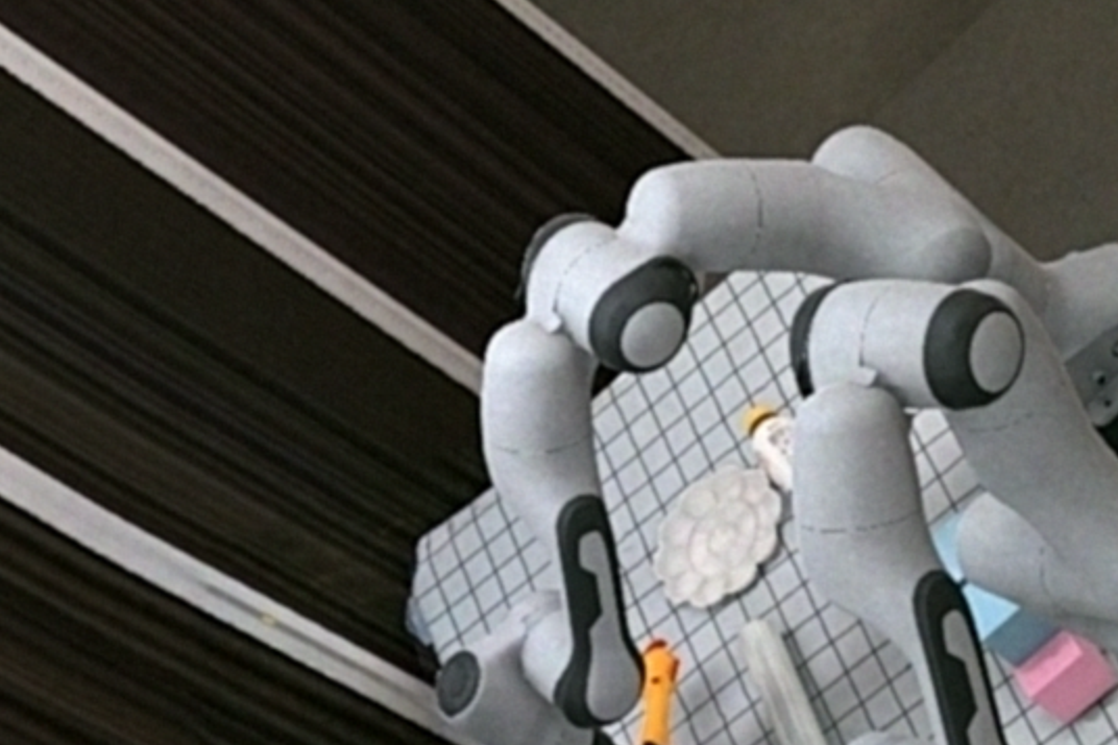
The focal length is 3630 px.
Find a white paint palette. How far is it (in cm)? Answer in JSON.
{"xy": [733, 535], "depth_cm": 413.6}
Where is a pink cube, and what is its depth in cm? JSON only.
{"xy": [1054, 668], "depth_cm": 364.9}
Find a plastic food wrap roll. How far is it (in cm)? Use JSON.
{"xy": [770, 681], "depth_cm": 394.6}
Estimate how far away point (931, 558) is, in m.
3.107
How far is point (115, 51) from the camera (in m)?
4.373
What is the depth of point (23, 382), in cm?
416.0
